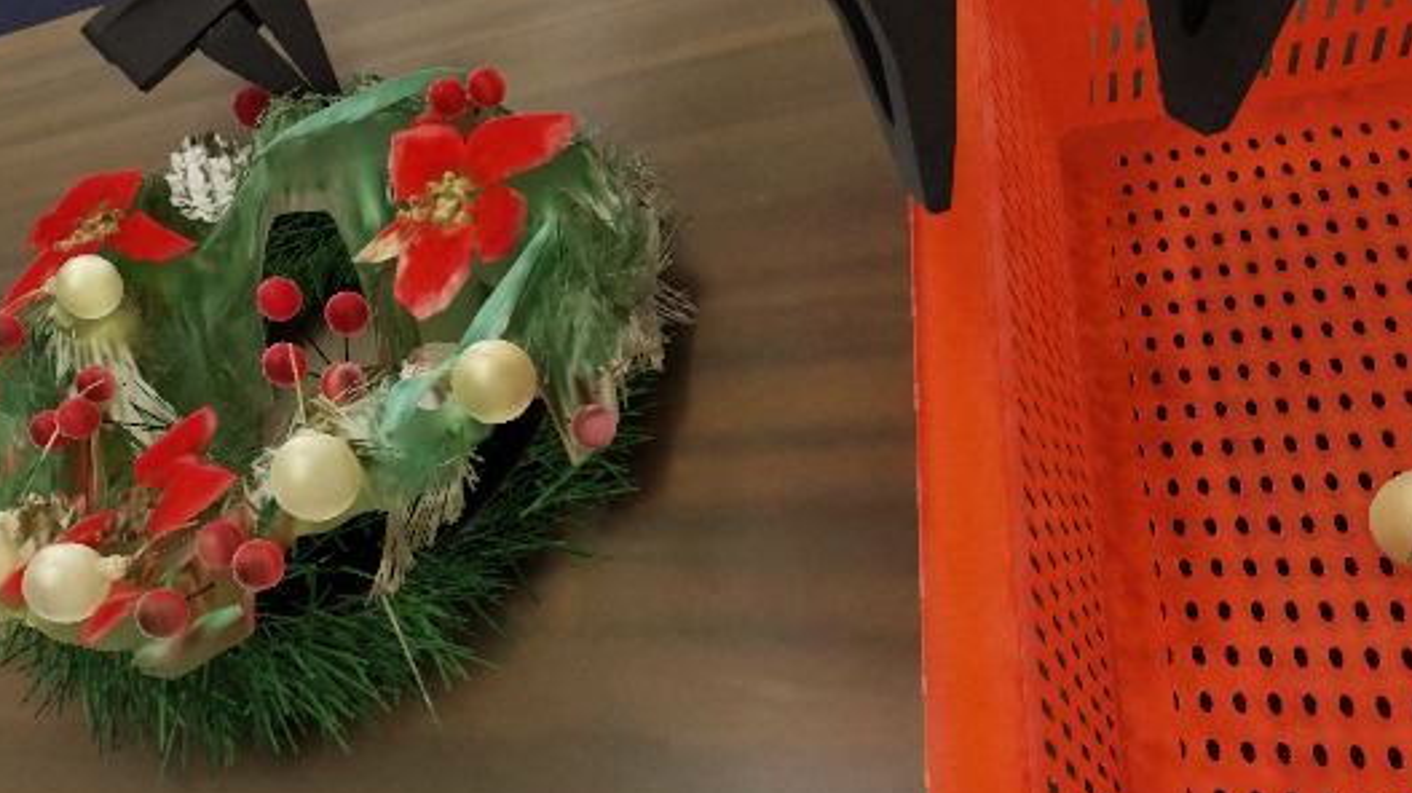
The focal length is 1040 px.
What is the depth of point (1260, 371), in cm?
28.0
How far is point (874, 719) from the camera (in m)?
0.28
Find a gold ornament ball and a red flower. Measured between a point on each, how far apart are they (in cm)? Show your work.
Gold ornament ball: at (505, 387), depth ≈ 29.0 cm
Red flower: at (448, 247), depth ≈ 33.3 cm
Offset in the image plane ≈ 5.1 cm
Depth offset = 33.3 - 29.0 = 4.3 cm
Straight-line distance = √(offset in the image plane² + depth offset²) = √(5.1² + 4.3²) = 6.7 cm
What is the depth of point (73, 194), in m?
0.44
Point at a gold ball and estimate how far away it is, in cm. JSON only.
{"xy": [309, 470], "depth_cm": 27.1}
